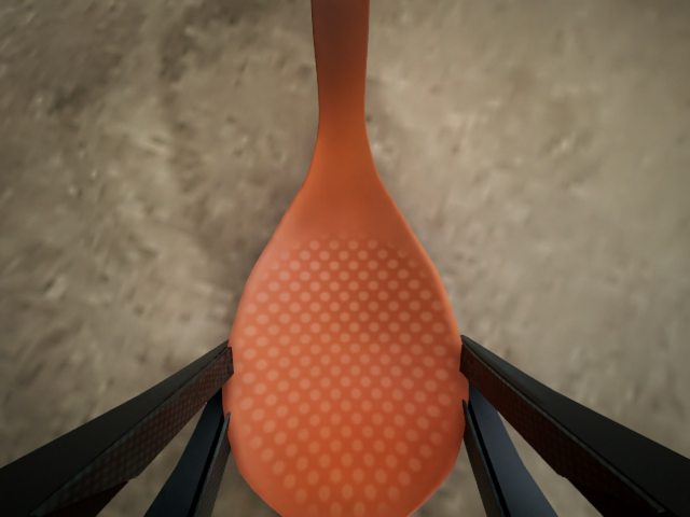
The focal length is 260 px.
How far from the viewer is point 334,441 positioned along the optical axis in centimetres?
8.6

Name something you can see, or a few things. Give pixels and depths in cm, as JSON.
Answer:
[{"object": "orange spoon", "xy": [362, 433], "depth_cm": 8.7}]

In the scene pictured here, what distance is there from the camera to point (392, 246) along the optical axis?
0.095m

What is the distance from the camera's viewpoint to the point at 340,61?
9.2 cm

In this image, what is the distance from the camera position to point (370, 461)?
0.276ft

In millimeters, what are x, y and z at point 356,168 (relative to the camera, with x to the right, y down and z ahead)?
(4, -32, 93)

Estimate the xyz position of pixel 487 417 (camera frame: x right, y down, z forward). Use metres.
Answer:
(0.043, 0.048, 0.079)

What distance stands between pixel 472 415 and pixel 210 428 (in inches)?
3.13

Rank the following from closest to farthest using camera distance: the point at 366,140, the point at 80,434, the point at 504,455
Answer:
the point at 80,434 → the point at 504,455 → the point at 366,140

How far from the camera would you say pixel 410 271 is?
0.093 m

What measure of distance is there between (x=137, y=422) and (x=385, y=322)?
7.1 centimetres

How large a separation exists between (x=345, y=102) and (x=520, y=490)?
12.6 centimetres

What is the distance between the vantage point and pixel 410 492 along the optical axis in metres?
0.079

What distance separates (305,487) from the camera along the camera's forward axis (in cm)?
8.0

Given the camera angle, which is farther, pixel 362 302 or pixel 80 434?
pixel 362 302

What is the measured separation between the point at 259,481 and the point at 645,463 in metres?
0.089

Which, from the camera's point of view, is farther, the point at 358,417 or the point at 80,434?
the point at 358,417

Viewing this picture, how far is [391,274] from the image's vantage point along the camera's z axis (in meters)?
0.095
